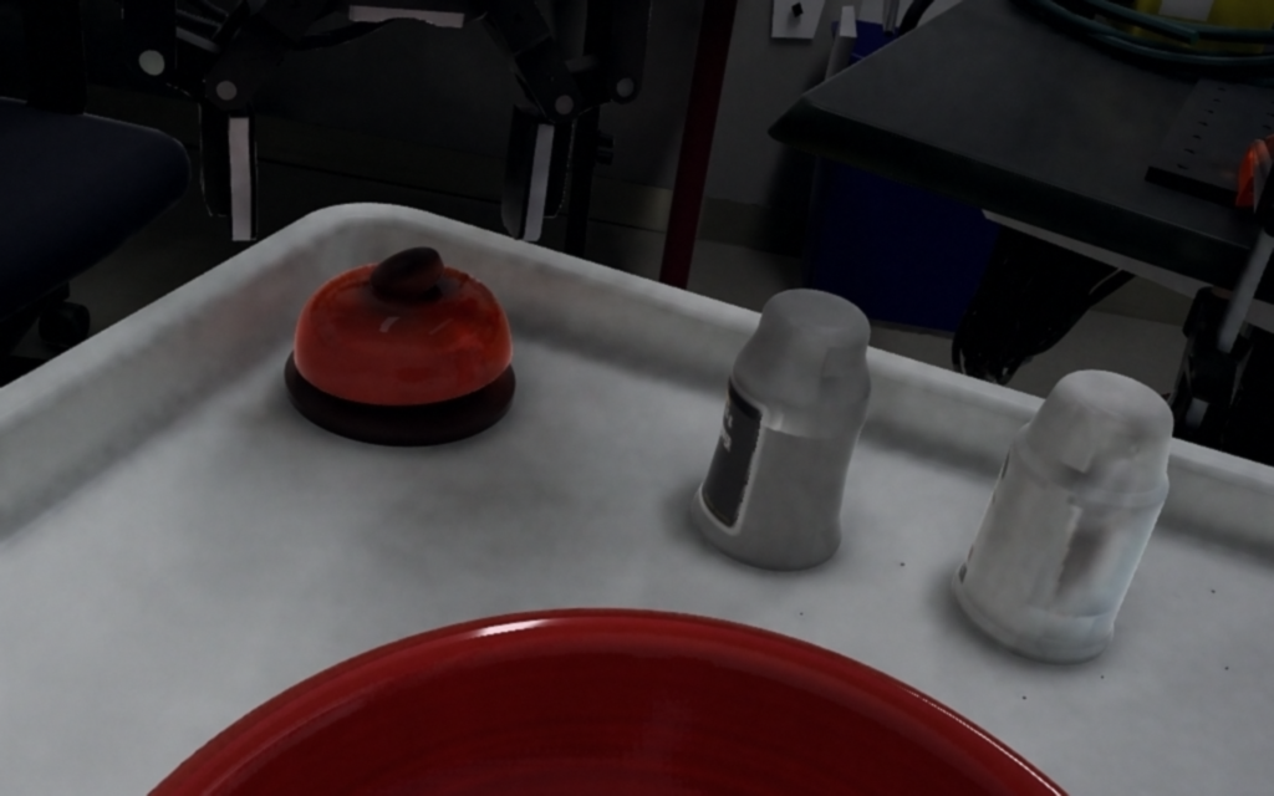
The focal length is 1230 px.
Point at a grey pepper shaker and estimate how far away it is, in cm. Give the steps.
Position in the image: (774, 454)
Endpoints: (757, 568), (815, 289)
Apparent span = sqrt((815 - 757)^2 + (568 - 289)^2) = 285 px
True span: about 7.7 cm
Depth = focal length * true span / apparent span = 1230 * 7.7 / 285 = 33.2 cm
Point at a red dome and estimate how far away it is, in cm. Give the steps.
Position in the image: (396, 321)
Endpoints: (284, 364), (511, 335)
Apparent span = sqrt((511 - 284)^2 + (364 - 335)^2) = 229 px
True span: about 7.1 cm
Depth = focal length * true span / apparent span = 1230 * 7.1 / 229 = 38.1 cm
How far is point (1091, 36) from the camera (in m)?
0.66
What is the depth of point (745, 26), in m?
2.16
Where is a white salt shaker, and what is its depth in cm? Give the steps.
Position in the image: (1066, 542)
Endpoints: (1014, 655), (1125, 376)
Apparent span = sqrt((1125 - 1014)^2 + (655 - 376)^2) = 300 px
True span: about 7.7 cm
Depth = focal length * true span / apparent span = 1230 * 7.7 / 300 = 31.6 cm
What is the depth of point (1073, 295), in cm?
59.9
